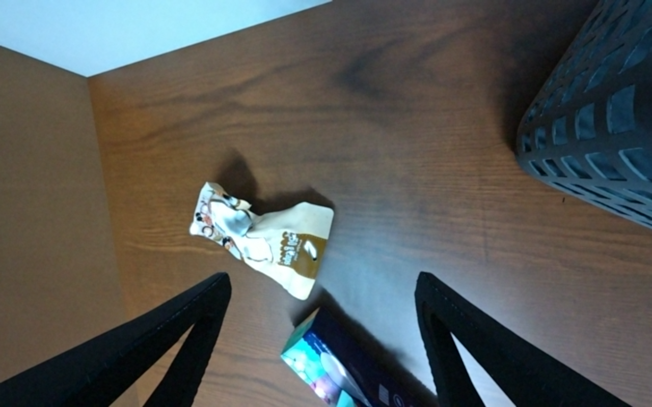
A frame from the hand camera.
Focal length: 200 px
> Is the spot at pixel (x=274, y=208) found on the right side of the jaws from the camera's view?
No
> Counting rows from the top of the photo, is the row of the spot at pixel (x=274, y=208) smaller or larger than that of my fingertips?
Smaller
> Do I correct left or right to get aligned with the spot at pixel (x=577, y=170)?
Right
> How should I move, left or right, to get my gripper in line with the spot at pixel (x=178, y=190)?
Left
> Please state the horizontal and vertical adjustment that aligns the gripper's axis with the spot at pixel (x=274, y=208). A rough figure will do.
Left 3 in, down 3 in
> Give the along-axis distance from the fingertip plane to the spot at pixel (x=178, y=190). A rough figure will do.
~11 in
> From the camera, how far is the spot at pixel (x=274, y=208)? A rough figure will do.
~13 in
